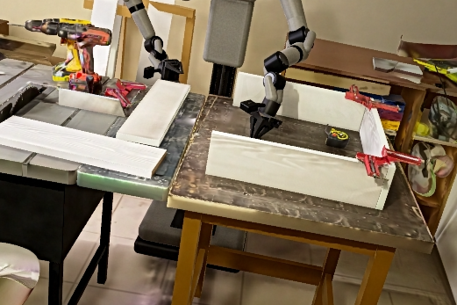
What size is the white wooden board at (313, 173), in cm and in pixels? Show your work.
True size: about 46.7 cm
Endpoints: (208, 152), (382, 187)
Size in the image = sqrt((382 - 208)^2 + (187 - 152)^2) = 177 px
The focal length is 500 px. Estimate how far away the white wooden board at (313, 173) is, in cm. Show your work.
Distance = focal length * true size / size in the image = 500 * 46.7 / 177 = 131.9 cm
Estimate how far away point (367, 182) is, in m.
1.317
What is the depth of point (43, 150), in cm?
129.6
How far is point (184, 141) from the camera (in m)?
1.506
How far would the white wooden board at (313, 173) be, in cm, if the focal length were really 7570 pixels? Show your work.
Distance = focal length * true size / size in the image = 7570 * 46.7 / 177 = 1997.3 cm
